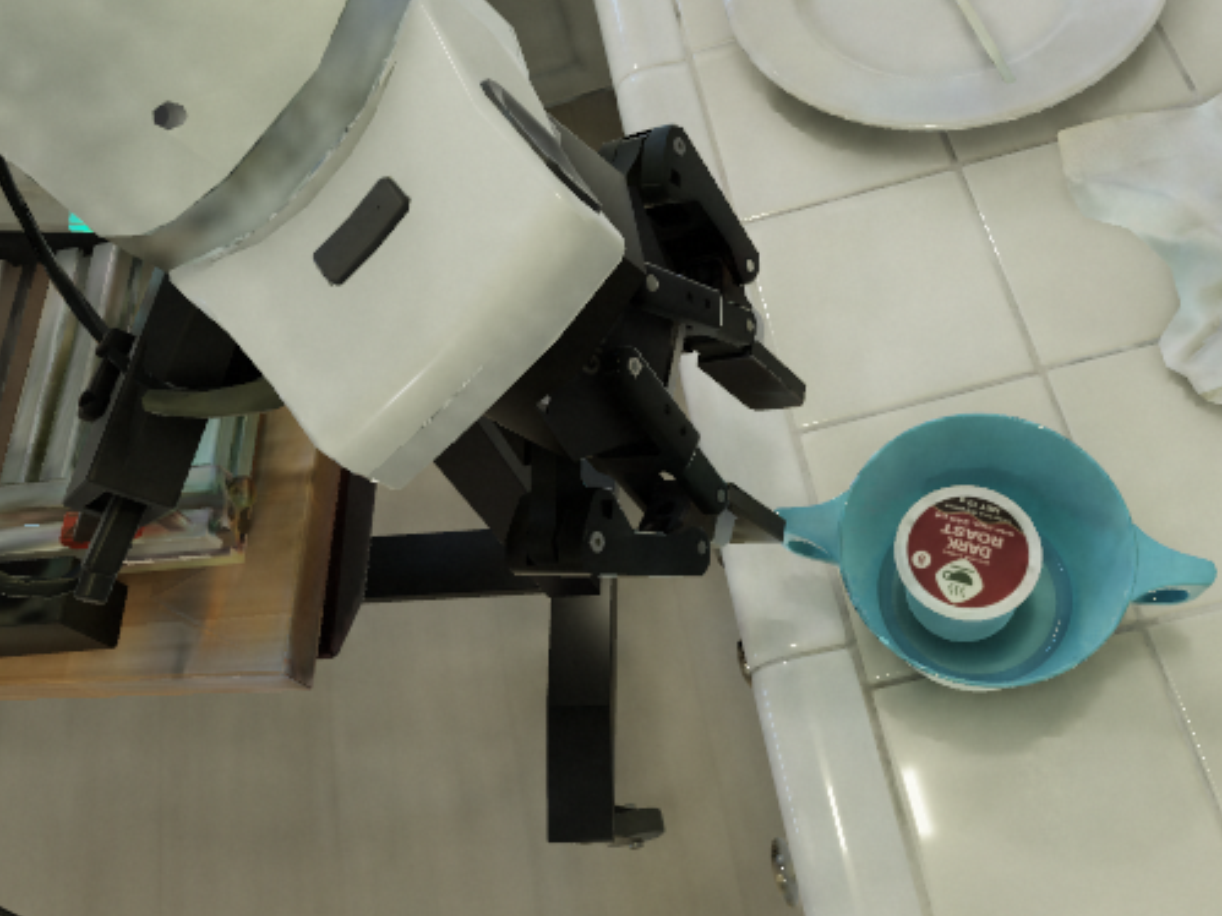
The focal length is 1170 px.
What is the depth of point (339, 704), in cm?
147.1
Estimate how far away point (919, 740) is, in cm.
43.1
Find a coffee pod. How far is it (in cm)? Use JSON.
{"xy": [983, 554], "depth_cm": 40.3}
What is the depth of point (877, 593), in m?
0.448
